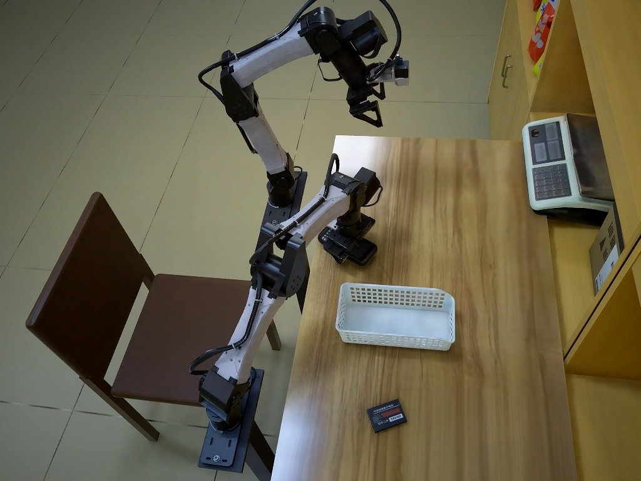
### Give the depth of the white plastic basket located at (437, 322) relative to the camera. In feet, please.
4.2 feet.

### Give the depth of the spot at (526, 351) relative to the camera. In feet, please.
4.0 feet.

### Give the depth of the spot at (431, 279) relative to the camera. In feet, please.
4.4 feet.

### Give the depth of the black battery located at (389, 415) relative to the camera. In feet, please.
3.8 feet.

